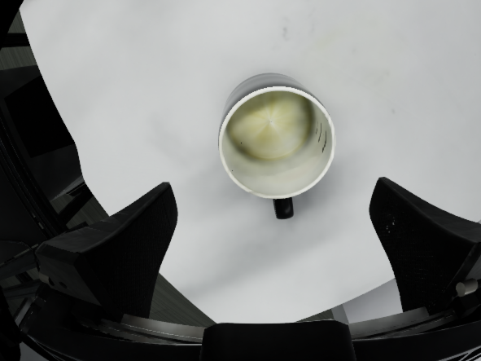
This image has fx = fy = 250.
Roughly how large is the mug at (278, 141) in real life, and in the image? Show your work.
Actual size ≈ 9.3 cm
Opposite edges: (227, 99), (321, 177)
Apparent size = √((321 - 227)² + (177 - 99)²) = 122 px
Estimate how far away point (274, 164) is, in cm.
25.5
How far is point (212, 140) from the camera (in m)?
0.260
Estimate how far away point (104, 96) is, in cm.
23.3
